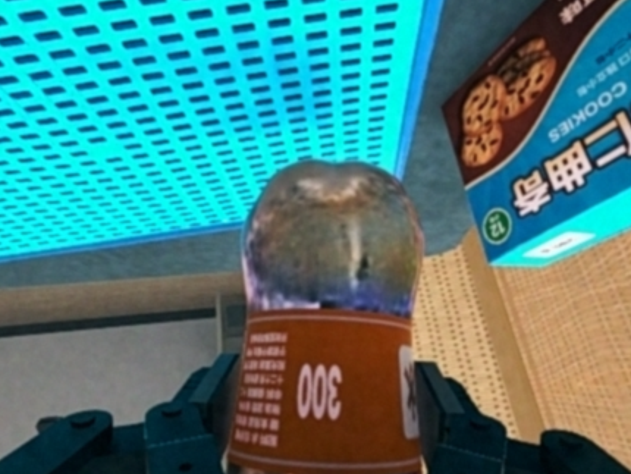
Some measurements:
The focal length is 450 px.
Q1. Report the depth value at the point at 207,220. No need to be exact.
A1. 11 in.

Q2. Compute the depth of the point at 22,264 in camera coordinates. No need to be exact.
A2. 22 in.

Q3. If you measured from the camera, how much farther would the point at 435,69 be than the point at 185,414? No need to be exact.
A3. 8 in.

Q4. Which of these two is further from the camera: the point at 596,94, the point at 198,134?
A4. The point at 596,94.

